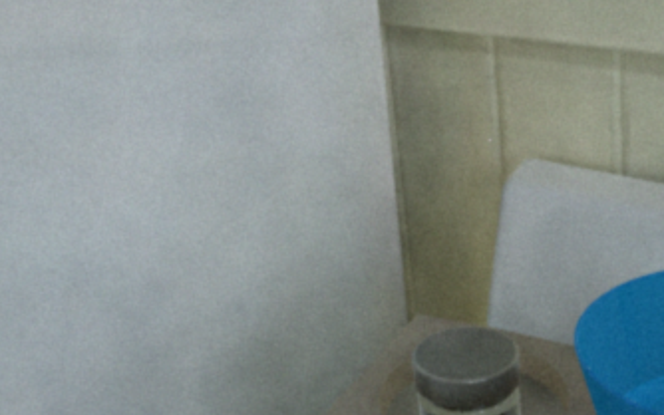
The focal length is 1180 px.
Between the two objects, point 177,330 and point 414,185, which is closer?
point 177,330

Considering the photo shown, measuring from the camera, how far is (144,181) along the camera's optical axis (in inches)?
22.43

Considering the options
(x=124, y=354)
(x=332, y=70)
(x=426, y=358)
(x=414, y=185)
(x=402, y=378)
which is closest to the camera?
(x=426, y=358)

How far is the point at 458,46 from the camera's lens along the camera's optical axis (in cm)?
74.5

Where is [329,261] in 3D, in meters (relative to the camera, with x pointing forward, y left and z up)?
(0.689, 0.002, -0.031)

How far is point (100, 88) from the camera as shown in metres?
0.540

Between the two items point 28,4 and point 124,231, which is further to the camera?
point 124,231

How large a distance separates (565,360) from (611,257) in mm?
159

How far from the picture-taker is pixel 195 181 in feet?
1.955

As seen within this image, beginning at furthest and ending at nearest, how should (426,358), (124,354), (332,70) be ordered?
(332,70)
(124,354)
(426,358)

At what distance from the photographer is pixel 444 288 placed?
0.838 metres

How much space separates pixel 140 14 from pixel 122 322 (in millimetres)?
149

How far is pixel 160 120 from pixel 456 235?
0.299m

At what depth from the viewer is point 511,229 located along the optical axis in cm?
71.2

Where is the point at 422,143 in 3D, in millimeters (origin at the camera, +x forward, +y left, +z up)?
(797, -61, 43)

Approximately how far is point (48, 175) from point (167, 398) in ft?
0.479

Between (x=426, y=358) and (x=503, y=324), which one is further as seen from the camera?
(x=503, y=324)

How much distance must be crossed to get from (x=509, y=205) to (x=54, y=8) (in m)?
0.314

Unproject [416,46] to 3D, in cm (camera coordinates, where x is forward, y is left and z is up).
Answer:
(76.7, -5.5, 10.4)

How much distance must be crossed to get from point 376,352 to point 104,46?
29.4cm

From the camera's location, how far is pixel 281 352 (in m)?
0.671

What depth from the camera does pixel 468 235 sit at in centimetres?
80.3

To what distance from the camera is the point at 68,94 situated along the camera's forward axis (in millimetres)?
527
